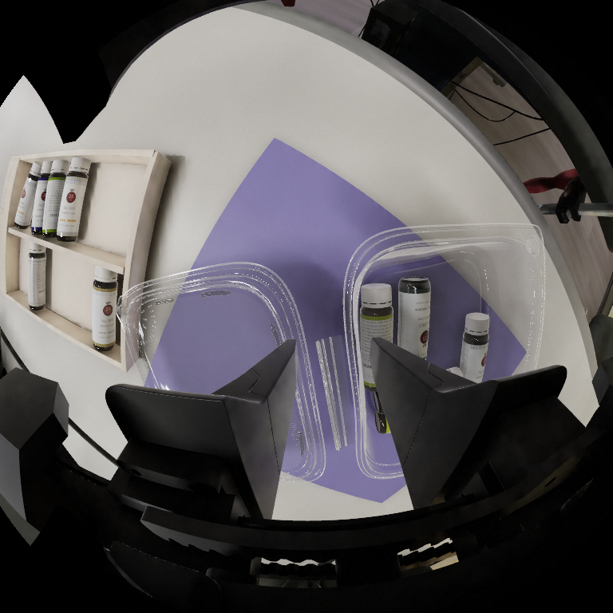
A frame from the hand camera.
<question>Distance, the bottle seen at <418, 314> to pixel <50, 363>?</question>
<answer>About 43.2 cm.</answer>
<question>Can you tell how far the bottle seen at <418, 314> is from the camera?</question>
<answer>About 16.3 cm.</answer>
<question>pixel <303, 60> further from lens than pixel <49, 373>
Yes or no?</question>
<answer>No.</answer>
